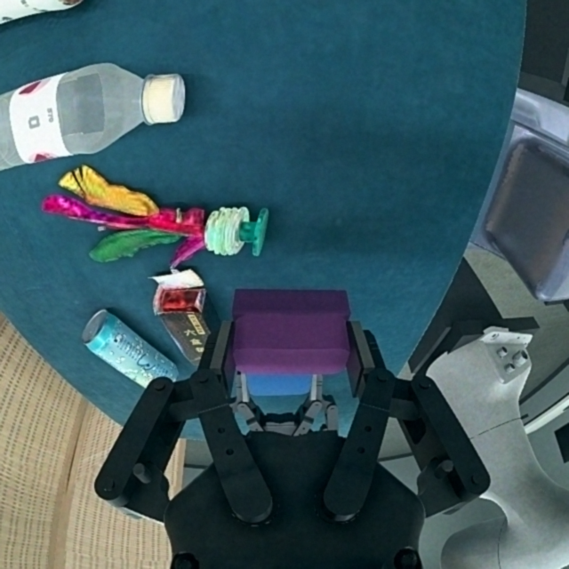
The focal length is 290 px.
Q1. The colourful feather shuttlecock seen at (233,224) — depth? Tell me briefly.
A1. 21.4 cm, roughly.

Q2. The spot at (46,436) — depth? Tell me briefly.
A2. 55.7 cm, roughly.

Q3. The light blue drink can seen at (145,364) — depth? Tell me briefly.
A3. 34.0 cm, roughly.

